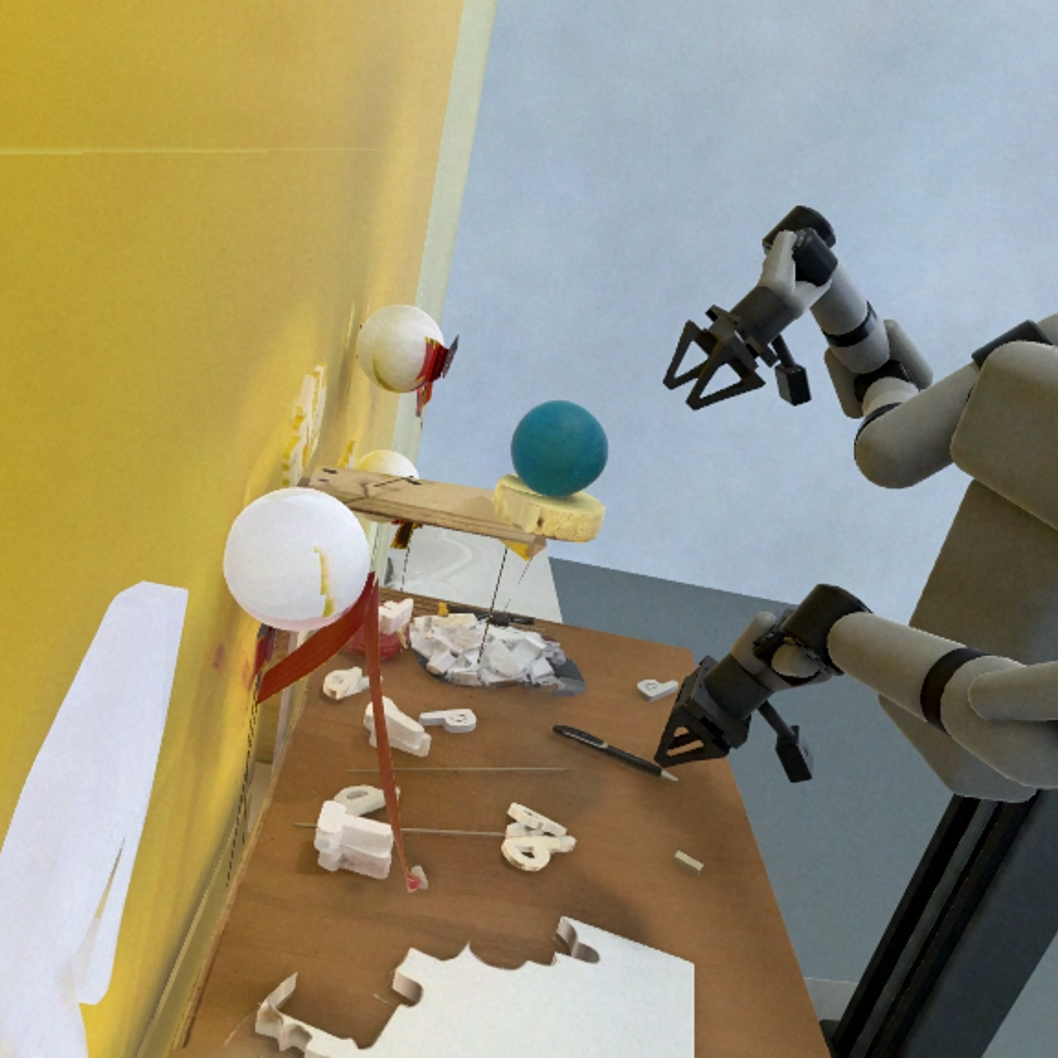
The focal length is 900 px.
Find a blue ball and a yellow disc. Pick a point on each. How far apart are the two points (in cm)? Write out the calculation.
Blue ball: pixel (566, 458), depth ≈ 74.1 cm
Yellow disc: pixel (533, 507), depth ≈ 75.0 cm
Offset in the image plane ≈ 4.8 cm
Depth offset = 75.0 − 74.1 = 0.9 cm
Distance = √(offset in the image plane² + depth offset²) = √(4.8² + 0.9²) = 4.9 cm
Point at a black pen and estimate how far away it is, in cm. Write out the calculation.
Location: (621, 755)
Edges: (549, 725), (677, 779)
Size in pixels = √((677 − 549)² + (779 − 725)²) = 139 px
Physical size ≈ 14.6 cm
Distance = focal length × physical size / size in pixels = 900 × 14.6 / 139 = 94.5 cm
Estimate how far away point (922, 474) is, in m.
0.96
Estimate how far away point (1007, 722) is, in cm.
55.7
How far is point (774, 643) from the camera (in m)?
0.82
